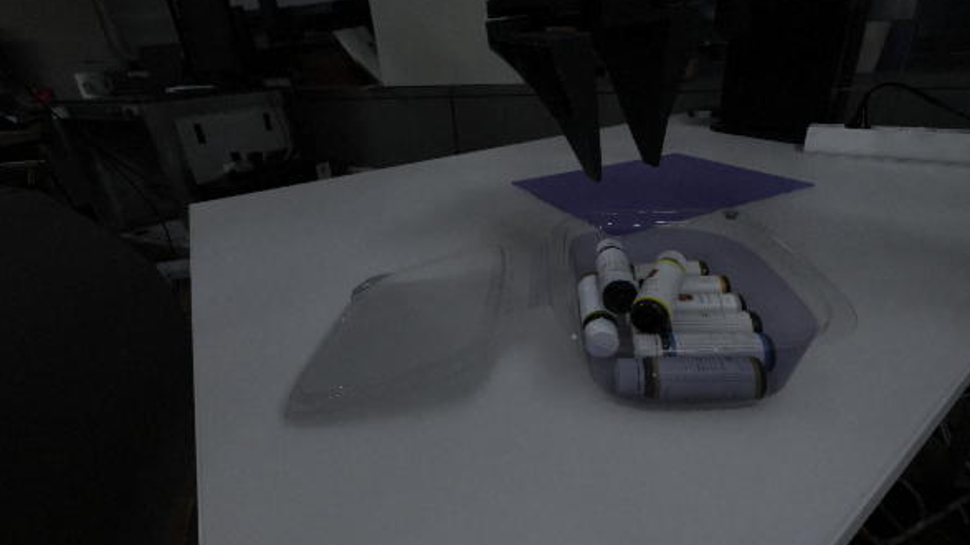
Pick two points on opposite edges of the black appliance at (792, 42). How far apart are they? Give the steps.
True size: about 25.5 cm
Edges: (712, 25), (839, 52)
Size in the image = sqrt((839 - 712)^2 + (52 - 25)^2) = 130 px
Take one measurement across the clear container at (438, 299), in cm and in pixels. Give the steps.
True size: about 32.5 cm
Edges: (333, 318), (851, 304)
Size in the image = sqrt((851 - 333)^2 + (318 - 304)^2) = 518 px
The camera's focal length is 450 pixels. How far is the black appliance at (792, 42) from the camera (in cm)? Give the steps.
Distance = focal length * true size / size in the image = 450 * 25.5 / 130 = 88.3 cm
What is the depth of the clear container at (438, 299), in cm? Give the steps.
Distance = focal length * true size / size in the image = 450 * 32.5 / 518 = 28.2 cm
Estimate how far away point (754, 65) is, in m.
0.891
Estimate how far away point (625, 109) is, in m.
0.283
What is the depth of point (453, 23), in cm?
196.0
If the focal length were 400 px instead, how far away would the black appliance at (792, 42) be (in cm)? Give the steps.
Distance = focal length * true size / size in the image = 400 * 25.5 / 130 = 78.5 cm
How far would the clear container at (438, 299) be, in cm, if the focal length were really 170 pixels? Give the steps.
Distance = focal length * true size / size in the image = 170 * 32.5 / 518 = 10.7 cm
